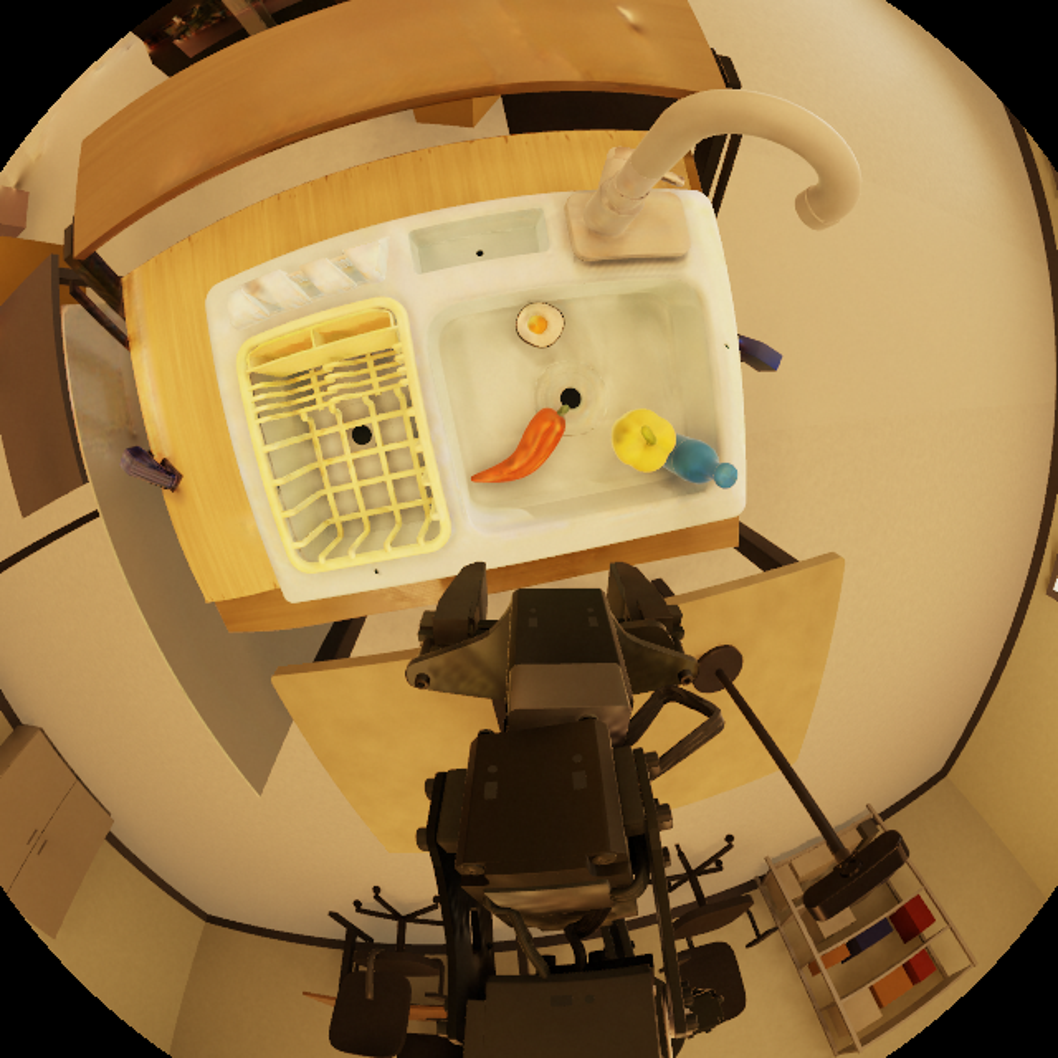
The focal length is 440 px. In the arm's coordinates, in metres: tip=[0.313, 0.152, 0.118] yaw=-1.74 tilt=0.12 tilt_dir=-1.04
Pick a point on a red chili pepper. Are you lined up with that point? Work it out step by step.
Red chili pepper: pixel (536, 447)
Going straight down, the gripper lands at: (519, 485)
Gap right in the picture: about 0.012 m
Gap up in the picture: about 0.037 m
Picture right, in the arm's axes = (cos(yaw), sin(yaw)) = (cos(-1.74), sin(-1.74)) = (-0.168, -0.986)
Picture up, in the arm's axes = (-sin(yaw), cos(yaw)) = (0.986, -0.168)
Move = gap right * picture right + gap up * picture up = 0.012 * (-0.168, -0.986) + 0.037 * (0.986, -0.168) = (0.034, -0.018) m
Goal = tip + move = (0.313, 0.152) + (0.034, -0.018) = (0.347, 0.134) m
Distance to move = sqrt(0.034^2 + (-0.018)^2) = 0.038 m
Lined up (within 0.02 m)? 0.038 >= 0.02, so no
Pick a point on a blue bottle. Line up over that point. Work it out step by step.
Blue bottle: pixel (688, 457)
Going straight down, the gripper lands at: (519, 485)
Gap right in the picture: about 0.119 m
Gap up in the picture: about 0.036 m
Picture right, in the arm's axes = (cos(yaw), sin(yaw)) = (cos(-1.74), sin(-1.74)) = (-0.168, -0.986)
Picture up, in the arm's axes = (-sin(yaw), cos(yaw)) = (0.986, -0.168)
Move = gap right * picture right + gap up * picture up = 0.119 * (-0.168, -0.986) + 0.036 * (0.986, -0.168) = (0.016, -0.123) m
Goal = tip + move = (0.313, 0.152) + (0.016, -0.123) = (0.329, 0.029) m
Distance to move = sqrt(0.016^2 + (-0.123)^2) = 0.124 m
Lined up already (within 0.02 m)? 0.124 >= 0.02, so no
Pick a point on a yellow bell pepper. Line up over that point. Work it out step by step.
Yellow bell pepper: pixel (637, 438)
Going straight down, the gripper lands at: (519, 485)
Gap right in the picture: about 0.079 m
Gap up in the picture: about 0.049 m
Picture right, in the arm's axes = (cos(yaw), sin(yaw)) = (cos(-1.74), sin(-1.74)) = (-0.168, -0.986)
Picture up, in the arm's axes = (-sin(yaw), cos(yaw)) = (0.986, -0.168)
Move = gap right * picture right + gap up * picture up = 0.079 * (-0.168, -0.986) + 0.049 * (0.986, -0.168) = (0.035, -0.086) m
Goal = tip + move = (0.313, 0.152) + (0.035, -0.086) = (0.348, 0.066) m
Distance to move = sqrt(0.035^2 + (-0.086)^2) = 0.093 m
Lined up already (within 0.02 m)? 0.093 >= 0.02, so no
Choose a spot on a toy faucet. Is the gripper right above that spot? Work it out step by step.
Toy faucet: pixel (620, 202)
Going straight down, the gripper lands at: (519, 485)
Gap right in the picture: about 0.049 m
Gap up in the picture: about 0.196 m
Picture right, in the arm's axes = (cos(yaw), sin(yaw)) = (cos(-1.74), sin(-1.74)) = (-0.168, -0.986)
Picture up, in the arm's axes = (-sin(yaw), cos(yaw)) = (0.986, -0.168)
Move = gap right * picture right + gap up * picture up = 0.049 * (-0.168, -0.986) + 0.196 * (0.986, -0.168) = (0.185, -0.081) m
Goal = tip + move = (0.313, 0.152) + (0.185, -0.081) = (0.498, 0.071) m
Distance to move = sqrt(0.185^2 + (-0.081)^2) = 0.202 m
Lined up (within 0.02 m)? 0.202 >= 0.02, so no
